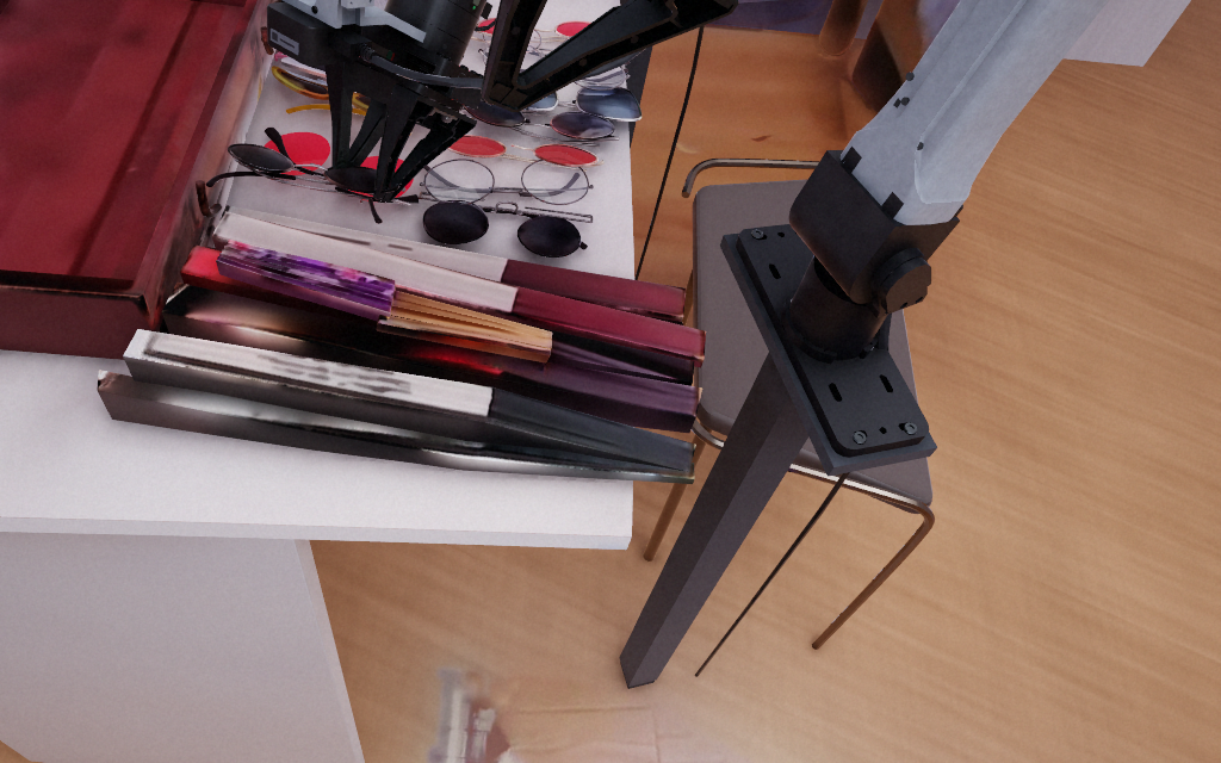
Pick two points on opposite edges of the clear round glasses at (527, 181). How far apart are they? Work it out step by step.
Actual size ≈ 12.8 cm
Endpoints: (423, 181), (588, 181)
Size in the image = 588 - 423 = 165 px
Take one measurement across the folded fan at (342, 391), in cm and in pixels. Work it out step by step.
Actual size ≈ 34.2 cm
Endpoints: (122, 355), (694, 449)
Size in the image = sqrt((694 - 122)^2 + (449 - 355)^2) = 580 px
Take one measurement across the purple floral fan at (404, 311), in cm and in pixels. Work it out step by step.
Actual size ≈ 20.3 cm
Endpoints: (221, 251), (548, 358)
Size in the image = sqrt((548 - 221)^2 + (358 - 251)^2) = 344 px
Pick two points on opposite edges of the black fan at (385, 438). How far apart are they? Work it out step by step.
Actual size ≈ 33.9 cm
Endpoints: (99, 393), (666, 482)
Size in the image = sqrt((666 - 99)^2 + (482 - 393)^2) = 574 px
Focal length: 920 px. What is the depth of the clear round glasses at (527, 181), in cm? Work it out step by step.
Depth = focal length * actual size / size in the image = 920 * 12.8 / 165 = 71.4 cm
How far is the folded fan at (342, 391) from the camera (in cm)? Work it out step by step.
Depth = focal length * actual size / size in the image = 920 * 34.2 / 580 = 54.2 cm
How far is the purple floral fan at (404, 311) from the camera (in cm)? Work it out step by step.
Depth = focal length * actual size / size in the image = 920 * 20.3 / 344 = 54.3 cm
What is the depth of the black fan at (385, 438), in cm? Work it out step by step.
Depth = focal length * actual size / size in the image = 920 * 33.9 / 574 = 54.3 cm
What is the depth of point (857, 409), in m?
0.616
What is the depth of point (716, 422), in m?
1.050
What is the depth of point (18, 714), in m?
0.927
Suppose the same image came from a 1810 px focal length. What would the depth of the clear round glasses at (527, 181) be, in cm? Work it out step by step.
Depth = focal length * actual size / size in the image = 1810 * 12.8 / 165 = 140.4 cm
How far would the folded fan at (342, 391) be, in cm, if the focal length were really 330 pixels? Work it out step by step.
Depth = focal length * actual size / size in the image = 330 * 34.2 / 580 = 19.5 cm
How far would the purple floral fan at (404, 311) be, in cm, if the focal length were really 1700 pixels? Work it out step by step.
Depth = focal length * actual size / size in the image = 1700 * 20.3 / 344 = 100.3 cm
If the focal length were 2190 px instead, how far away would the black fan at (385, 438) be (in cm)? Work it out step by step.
Depth = focal length * actual size / size in the image = 2190 * 33.9 / 574 = 129.3 cm
